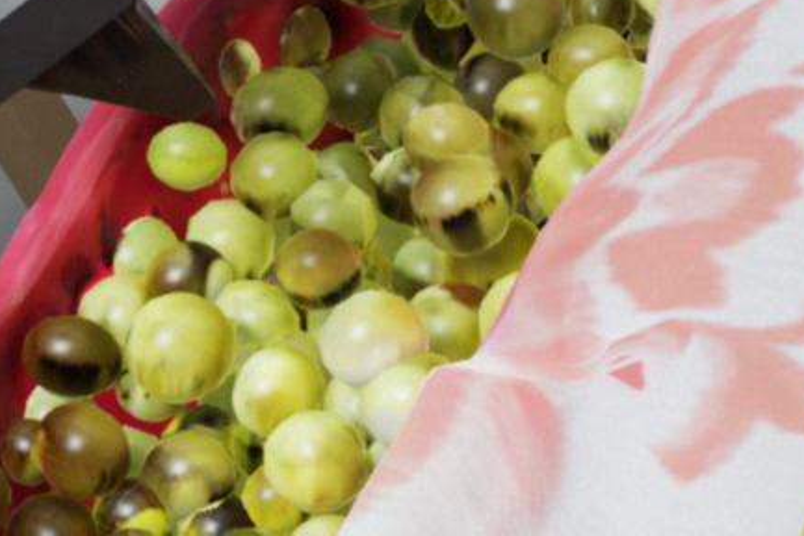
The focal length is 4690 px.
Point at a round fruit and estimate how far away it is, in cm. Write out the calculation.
Position in the image: (452, 206)
Endpoints: (427, 167), (499, 240)
Size in pixels = √((499 − 427)² + (240 − 167)²) = 103 px
Physical size ≈ 3.2 cm
Depth = focal length × physical size / size in pixels = 4690 × 3.2 / 103 = 145.7 cm
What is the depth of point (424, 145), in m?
1.504
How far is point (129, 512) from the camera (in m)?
1.475
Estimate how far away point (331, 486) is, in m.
1.443
